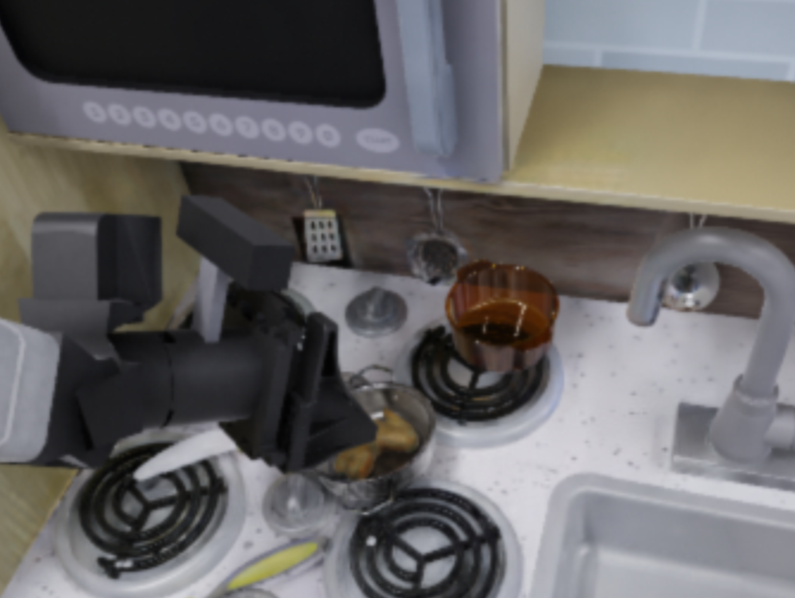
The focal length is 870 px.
The silver metal pot at (401, 472) sits 0.596 meters from the camera.
A grasp on the clear brown orange pot at (501, 299) requires a jaw opening of about 0.088 meters.
Between the tap spout and the clear brown orange pot at (501, 299), the one that comes first in depth is the tap spout.
The distance separating the silver metal pot at (401, 472) and the clear brown orange pot at (501, 299) is roughly 0.190 meters.
